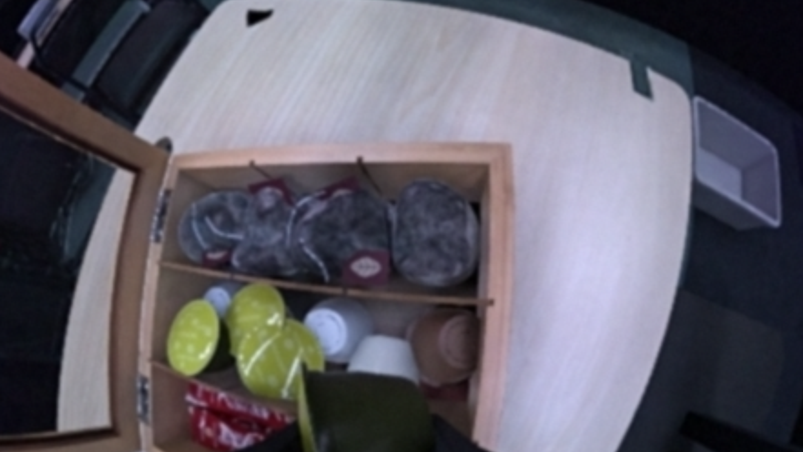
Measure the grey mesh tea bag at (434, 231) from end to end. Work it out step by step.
Actual size ≈ 5.3 cm
Edges: (434, 180), (434, 278)
Apparent size = 278 - 180 = 98 px
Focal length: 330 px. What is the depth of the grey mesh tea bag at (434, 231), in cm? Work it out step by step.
Depth = focal length * actual size / apparent size = 330 * 5.3 / 98 = 17.8 cm
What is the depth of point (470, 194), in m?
0.21
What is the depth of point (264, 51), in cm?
32.3
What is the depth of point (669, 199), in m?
0.20
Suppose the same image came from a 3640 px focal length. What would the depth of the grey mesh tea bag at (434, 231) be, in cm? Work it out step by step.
Depth = focal length * actual size / apparent size = 3640 * 5.3 / 98 = 196.9 cm
